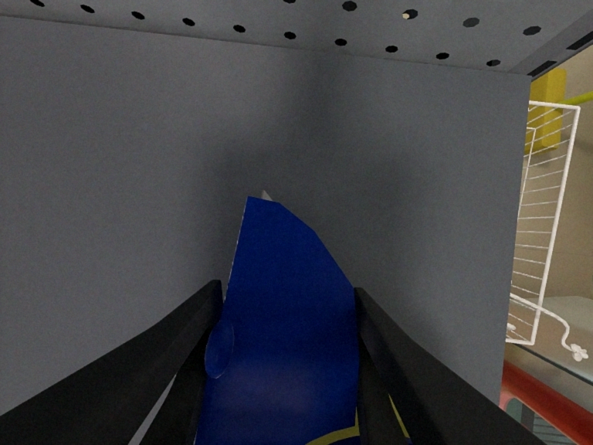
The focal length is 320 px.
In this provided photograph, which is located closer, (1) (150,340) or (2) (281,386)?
(1) (150,340)

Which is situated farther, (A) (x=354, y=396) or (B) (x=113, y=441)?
(A) (x=354, y=396)

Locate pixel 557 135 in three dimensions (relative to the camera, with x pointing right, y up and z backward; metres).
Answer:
(0.878, 0.292, -1.062)

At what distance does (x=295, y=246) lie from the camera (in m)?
0.094

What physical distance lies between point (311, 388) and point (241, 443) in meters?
0.026

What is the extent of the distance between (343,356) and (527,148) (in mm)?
1345

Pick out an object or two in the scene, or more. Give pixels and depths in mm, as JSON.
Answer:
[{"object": "white wire basket", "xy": [577, 351], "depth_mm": 519}]

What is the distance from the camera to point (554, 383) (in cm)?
60.1

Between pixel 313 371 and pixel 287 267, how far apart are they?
32 mm

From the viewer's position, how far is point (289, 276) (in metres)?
0.094

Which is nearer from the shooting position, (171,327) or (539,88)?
(171,327)

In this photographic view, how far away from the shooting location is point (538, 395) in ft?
1.952

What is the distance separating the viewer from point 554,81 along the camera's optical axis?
3.494 feet

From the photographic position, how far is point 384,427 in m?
0.085

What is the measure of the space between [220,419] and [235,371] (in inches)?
0.58

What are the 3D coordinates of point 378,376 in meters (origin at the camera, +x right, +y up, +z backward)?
(0.024, -0.045, -0.093)

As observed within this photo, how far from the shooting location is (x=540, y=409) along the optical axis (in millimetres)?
588

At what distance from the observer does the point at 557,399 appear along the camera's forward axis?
1.831ft
